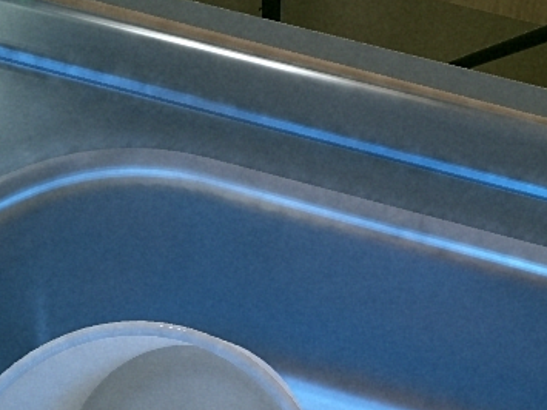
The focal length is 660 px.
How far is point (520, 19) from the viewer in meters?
1.314

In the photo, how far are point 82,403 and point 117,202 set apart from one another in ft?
0.208

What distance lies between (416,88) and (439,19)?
1165mm

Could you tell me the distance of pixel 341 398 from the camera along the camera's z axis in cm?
35.2

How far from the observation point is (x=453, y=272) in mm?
202

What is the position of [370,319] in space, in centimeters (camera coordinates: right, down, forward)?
(4.0, 4.8, 27.2)

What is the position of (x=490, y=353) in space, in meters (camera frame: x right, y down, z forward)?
(0.089, 0.061, 0.267)

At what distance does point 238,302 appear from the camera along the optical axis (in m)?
0.307

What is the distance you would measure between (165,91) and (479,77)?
0.404 feet

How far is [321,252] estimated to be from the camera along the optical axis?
218mm

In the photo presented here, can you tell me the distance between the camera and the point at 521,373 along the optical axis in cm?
28.1

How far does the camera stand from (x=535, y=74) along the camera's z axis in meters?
1.270

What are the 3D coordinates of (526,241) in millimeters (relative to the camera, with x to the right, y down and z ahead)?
(72, 10, 189)

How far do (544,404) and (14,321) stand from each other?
0.245 m

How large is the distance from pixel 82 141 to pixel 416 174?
10.0 centimetres

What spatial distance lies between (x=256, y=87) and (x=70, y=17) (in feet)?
0.205

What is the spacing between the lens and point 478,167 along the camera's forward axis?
0.633 ft

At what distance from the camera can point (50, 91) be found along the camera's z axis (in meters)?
0.207
